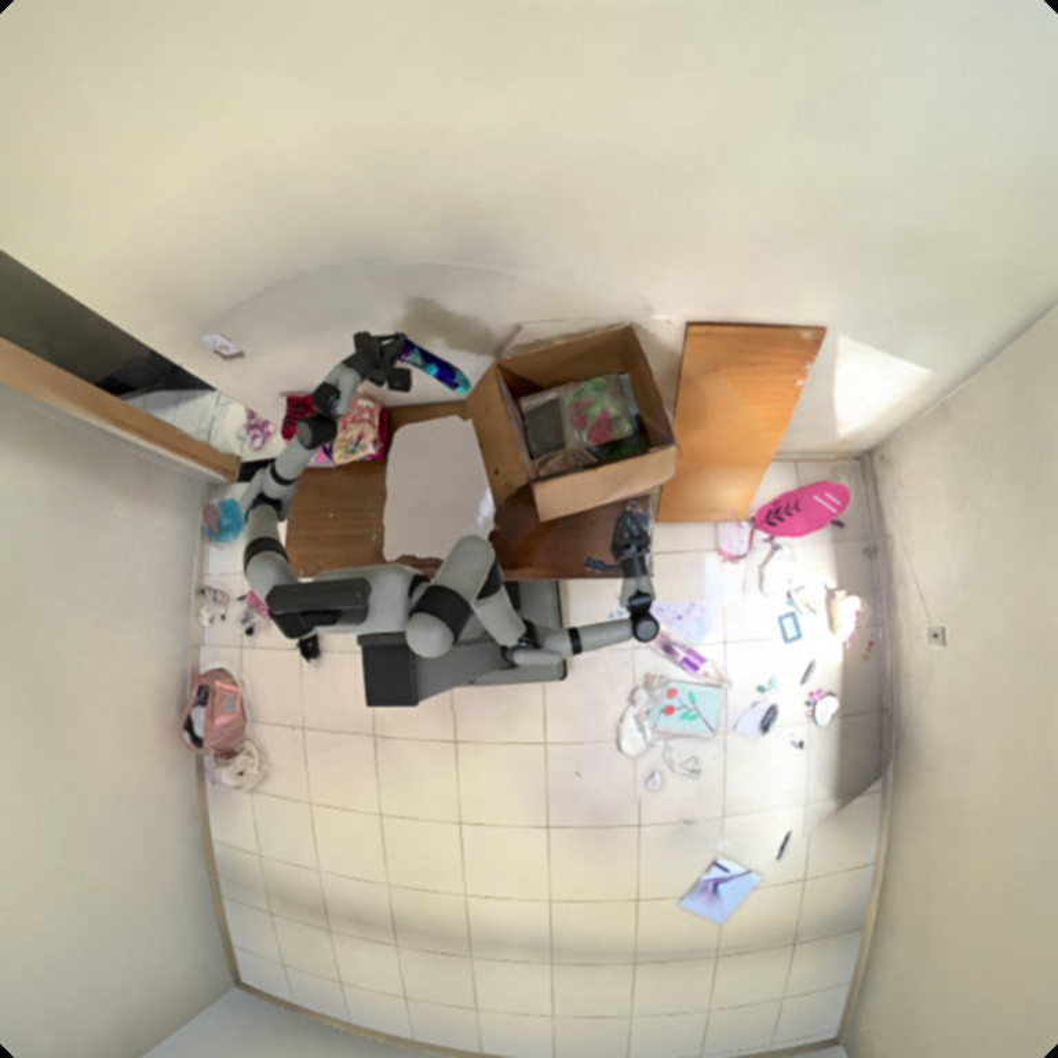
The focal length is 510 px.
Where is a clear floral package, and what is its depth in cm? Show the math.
Location: (587, 413)
Edges: (562, 419), (625, 404)
Apparent span = sqrt((625 - 562)^2 + (419 - 404)^2) = 65 px
Physical span ≈ 16.6 cm
Depth = focal length * physical span / apparent span = 510 * 16.6 / 65 = 130.2 cm
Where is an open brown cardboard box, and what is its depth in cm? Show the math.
Location: (550, 496)
Edges: (480, 451), (663, 401)
Apparent span = sqrt((663 - 480)^2 + (451 - 401)^2) = 190 px
Physical span ≈ 44.3 cm
Depth = focal length * physical span / apparent span = 510 * 44.3 / 190 = 118.9 cm
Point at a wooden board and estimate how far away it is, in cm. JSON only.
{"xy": [729, 391], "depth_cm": 131.0}
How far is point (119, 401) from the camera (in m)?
1.629
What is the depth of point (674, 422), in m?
1.462
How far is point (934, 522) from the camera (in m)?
1.453
